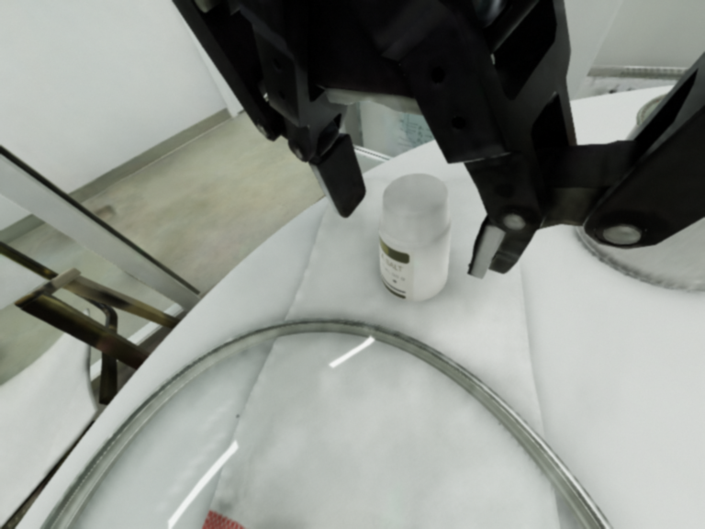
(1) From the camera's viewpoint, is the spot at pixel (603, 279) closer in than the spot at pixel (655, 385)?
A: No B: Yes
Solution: A
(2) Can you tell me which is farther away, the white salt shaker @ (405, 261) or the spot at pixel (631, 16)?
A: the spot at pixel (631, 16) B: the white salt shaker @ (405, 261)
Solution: A
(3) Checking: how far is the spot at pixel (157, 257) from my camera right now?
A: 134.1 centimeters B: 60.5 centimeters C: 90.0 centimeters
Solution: A
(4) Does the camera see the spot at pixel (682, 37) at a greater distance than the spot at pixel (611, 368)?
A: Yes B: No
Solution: A
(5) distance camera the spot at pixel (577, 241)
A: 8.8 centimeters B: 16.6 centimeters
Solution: B
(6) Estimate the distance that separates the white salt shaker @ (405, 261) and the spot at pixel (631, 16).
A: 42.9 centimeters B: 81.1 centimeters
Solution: B
